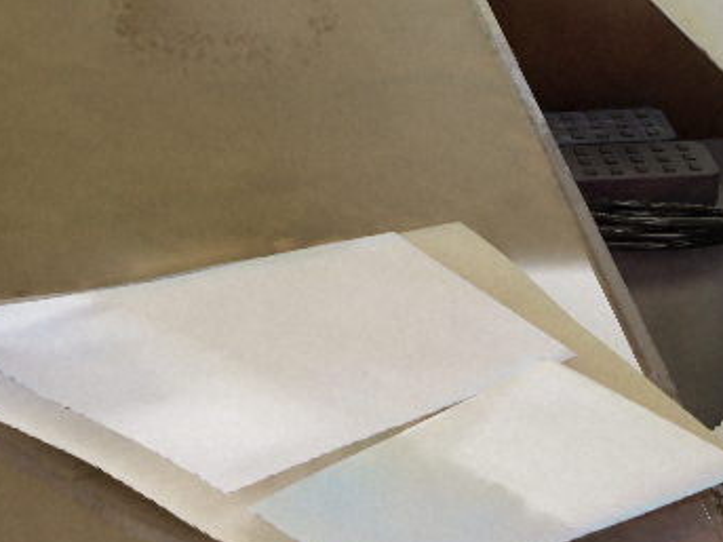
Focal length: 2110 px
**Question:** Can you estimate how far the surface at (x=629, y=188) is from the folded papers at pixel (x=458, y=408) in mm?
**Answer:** 718mm

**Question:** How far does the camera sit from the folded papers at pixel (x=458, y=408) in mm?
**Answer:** 326mm

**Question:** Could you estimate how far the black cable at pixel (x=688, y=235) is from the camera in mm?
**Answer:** 997mm

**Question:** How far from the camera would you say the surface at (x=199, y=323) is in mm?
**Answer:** 350mm

